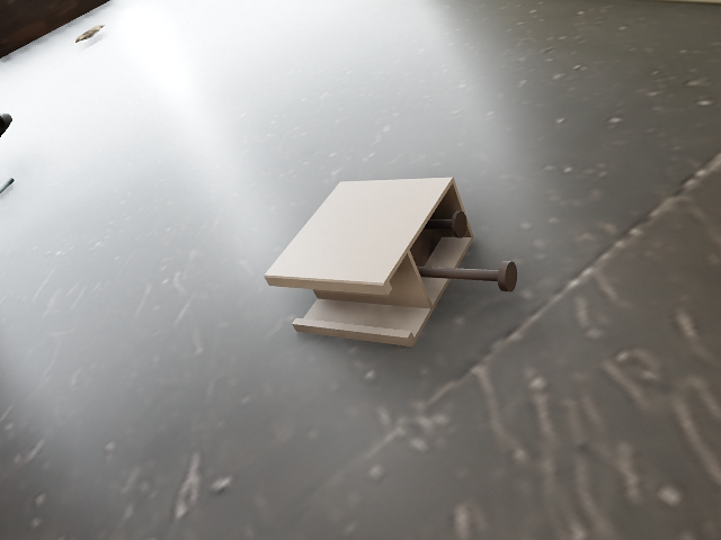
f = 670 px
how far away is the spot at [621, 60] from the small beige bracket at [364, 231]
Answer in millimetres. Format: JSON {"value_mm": 125}
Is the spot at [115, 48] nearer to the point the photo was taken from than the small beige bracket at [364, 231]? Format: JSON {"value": false}
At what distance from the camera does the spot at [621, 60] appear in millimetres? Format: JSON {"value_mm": 229}
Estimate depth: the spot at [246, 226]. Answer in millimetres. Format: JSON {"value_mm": 237}
